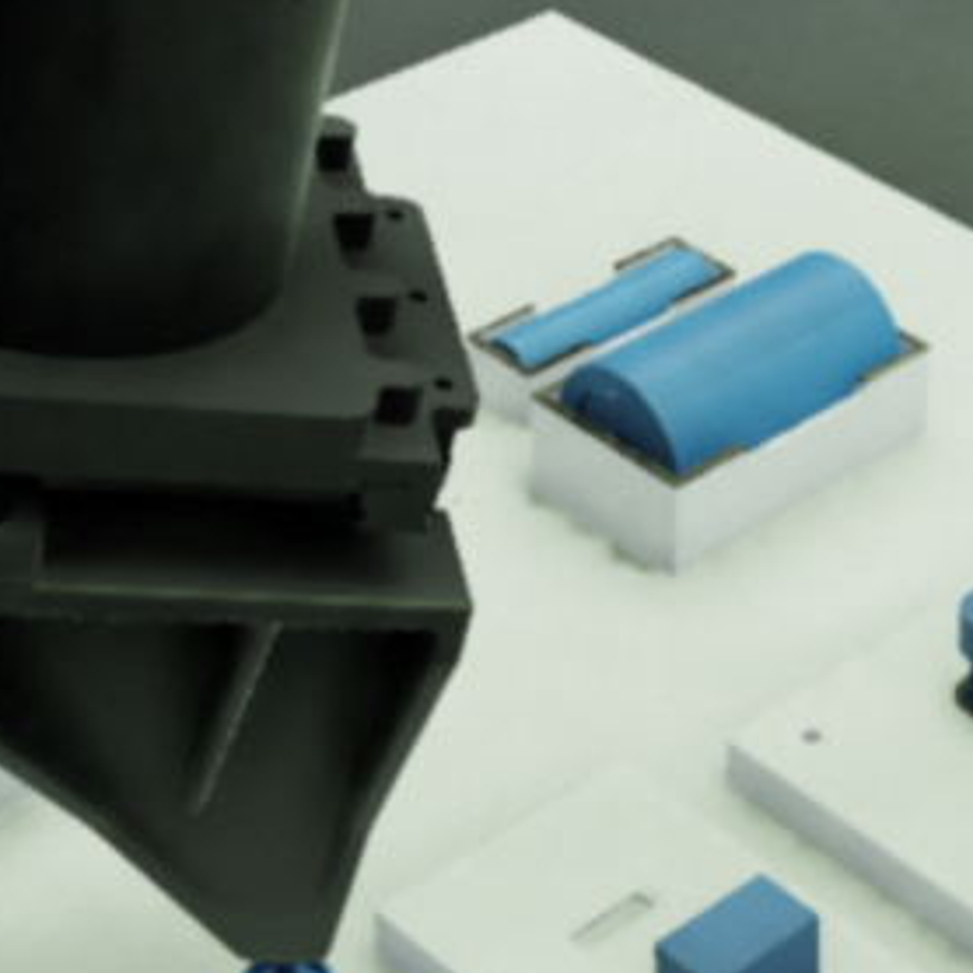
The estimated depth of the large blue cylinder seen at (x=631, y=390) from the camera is fifty-six centimetres.
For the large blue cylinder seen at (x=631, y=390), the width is three centimetres.
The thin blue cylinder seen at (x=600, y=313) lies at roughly sixty-one centimetres from the camera.
